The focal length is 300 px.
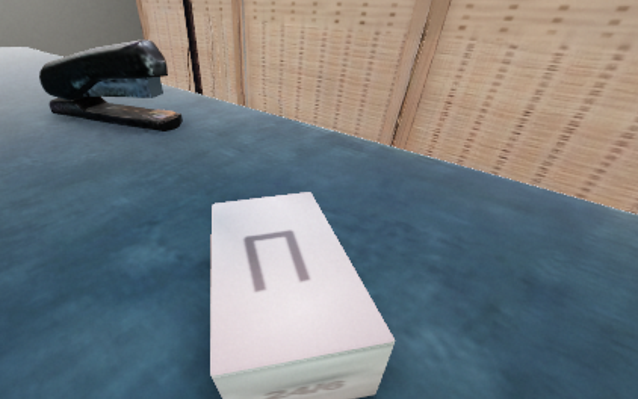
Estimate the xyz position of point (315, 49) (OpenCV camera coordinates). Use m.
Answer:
(-0.032, -0.334, 0.748)

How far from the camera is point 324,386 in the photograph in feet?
0.201

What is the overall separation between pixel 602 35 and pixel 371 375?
64.1 centimetres

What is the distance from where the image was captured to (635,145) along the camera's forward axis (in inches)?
21.65

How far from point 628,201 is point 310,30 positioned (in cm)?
65.4

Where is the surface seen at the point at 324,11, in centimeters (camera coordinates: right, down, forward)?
(-1.1, -38.8, 70.7)

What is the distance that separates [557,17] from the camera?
0.548 m

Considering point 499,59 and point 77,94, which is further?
point 499,59

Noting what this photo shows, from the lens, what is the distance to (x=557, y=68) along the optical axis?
0.565 meters

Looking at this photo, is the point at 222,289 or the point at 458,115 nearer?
the point at 222,289

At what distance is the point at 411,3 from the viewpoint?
631 mm

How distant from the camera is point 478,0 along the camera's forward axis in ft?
1.922

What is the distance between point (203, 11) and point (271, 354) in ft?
3.372

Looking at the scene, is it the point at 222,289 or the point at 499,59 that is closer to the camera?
the point at 222,289

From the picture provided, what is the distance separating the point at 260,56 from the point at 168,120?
688 mm

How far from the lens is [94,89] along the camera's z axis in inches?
8.47

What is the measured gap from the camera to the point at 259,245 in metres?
0.077
